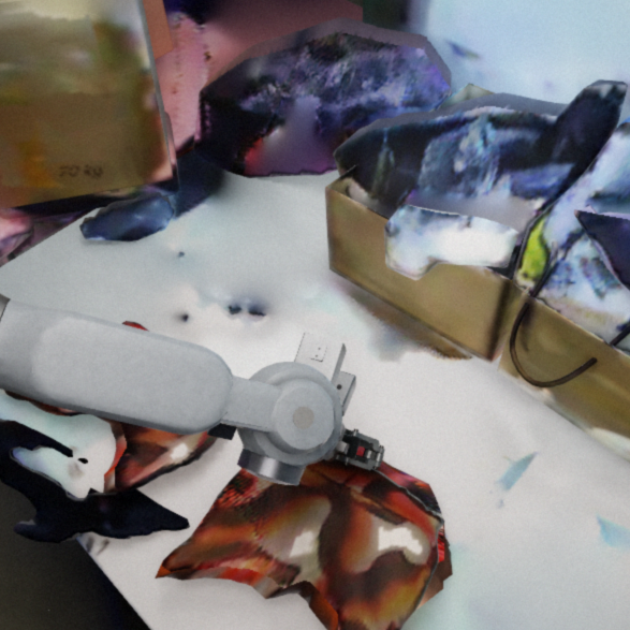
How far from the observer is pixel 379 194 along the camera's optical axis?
3.358 feet

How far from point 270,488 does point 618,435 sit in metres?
0.456

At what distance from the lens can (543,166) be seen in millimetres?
962

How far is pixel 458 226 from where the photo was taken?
2.988ft

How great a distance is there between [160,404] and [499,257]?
0.513 metres

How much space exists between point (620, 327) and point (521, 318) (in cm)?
11.9

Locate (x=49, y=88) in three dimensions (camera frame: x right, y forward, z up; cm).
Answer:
(-39.9, 106.7, 34.1)

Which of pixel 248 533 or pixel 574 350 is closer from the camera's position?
pixel 248 533

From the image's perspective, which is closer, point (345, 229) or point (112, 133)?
point (345, 229)

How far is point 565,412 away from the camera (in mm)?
963

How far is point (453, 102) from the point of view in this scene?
1.146m

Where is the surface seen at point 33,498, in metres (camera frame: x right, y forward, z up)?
(-0.363, 0.912, -0.237)

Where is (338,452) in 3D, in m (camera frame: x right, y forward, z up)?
(0.026, 0.785, -0.154)

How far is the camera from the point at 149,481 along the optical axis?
35.66 inches

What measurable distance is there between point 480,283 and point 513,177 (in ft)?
0.527

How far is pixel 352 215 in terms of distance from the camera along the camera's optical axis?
1.021 m

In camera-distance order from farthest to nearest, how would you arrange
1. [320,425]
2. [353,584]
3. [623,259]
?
1. [623,259]
2. [353,584]
3. [320,425]

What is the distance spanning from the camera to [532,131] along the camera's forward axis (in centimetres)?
99.1

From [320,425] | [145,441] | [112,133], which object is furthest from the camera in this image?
[112,133]

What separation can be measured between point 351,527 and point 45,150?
780 mm

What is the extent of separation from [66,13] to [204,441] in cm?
62.2

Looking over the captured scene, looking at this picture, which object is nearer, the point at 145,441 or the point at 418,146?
the point at 145,441

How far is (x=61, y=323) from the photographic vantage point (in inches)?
20.87
